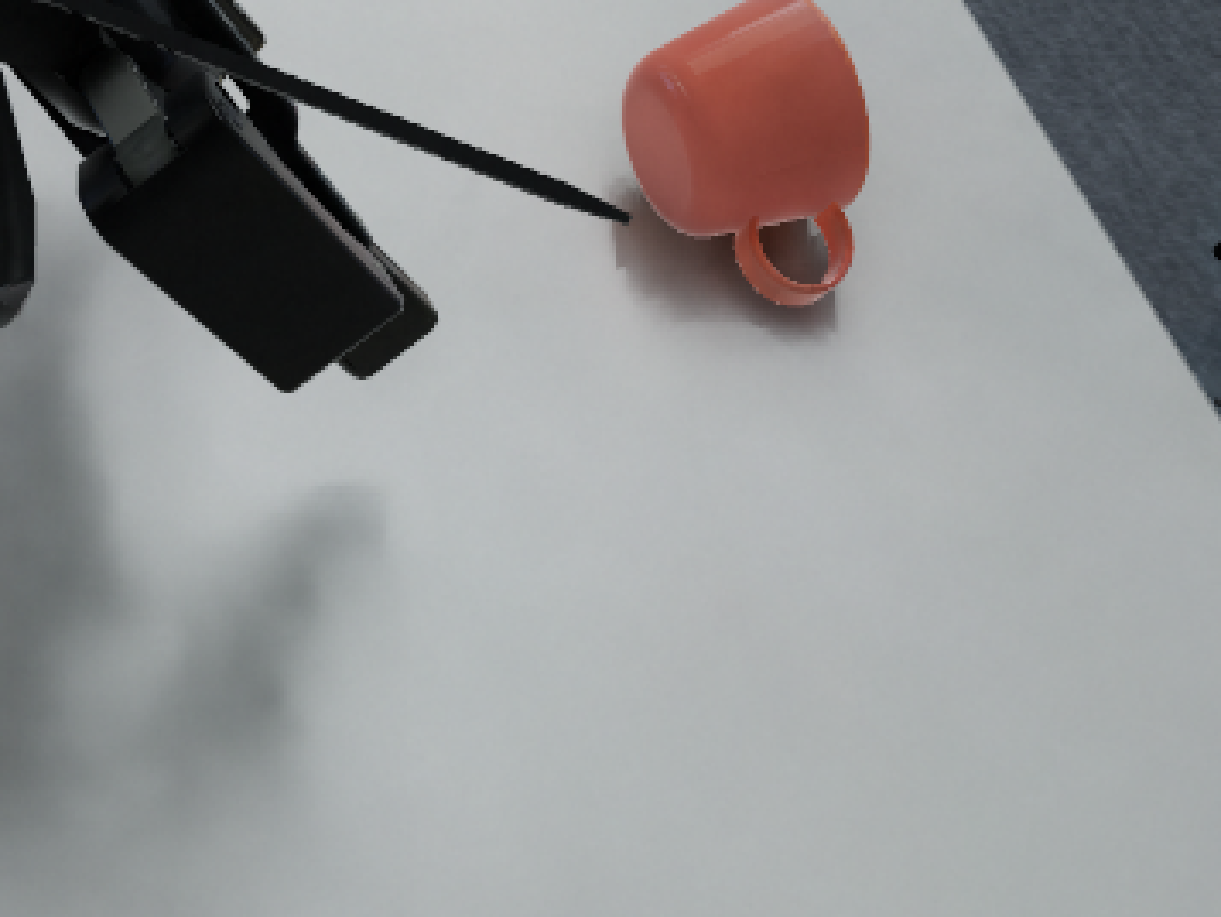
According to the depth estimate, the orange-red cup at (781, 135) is 422 millimetres from the camera.
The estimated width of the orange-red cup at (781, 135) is 57 millimetres.
